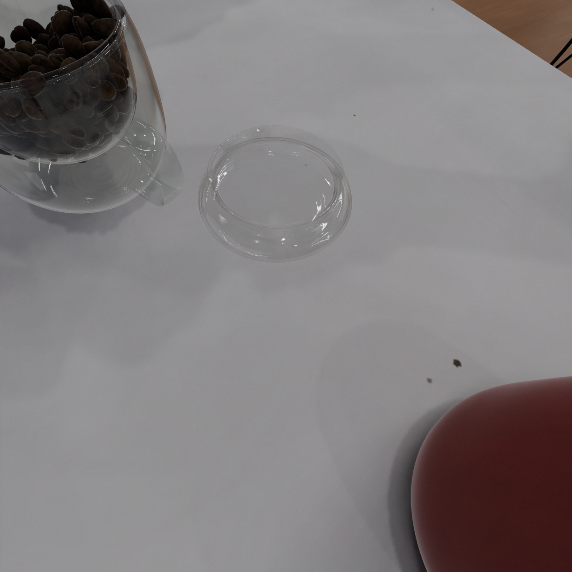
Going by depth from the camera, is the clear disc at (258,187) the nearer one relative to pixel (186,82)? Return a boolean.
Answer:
true
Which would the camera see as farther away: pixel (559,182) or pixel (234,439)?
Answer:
pixel (559,182)
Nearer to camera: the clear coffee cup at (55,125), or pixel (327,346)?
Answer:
The clear coffee cup at (55,125).
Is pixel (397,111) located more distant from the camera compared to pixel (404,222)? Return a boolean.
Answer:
true
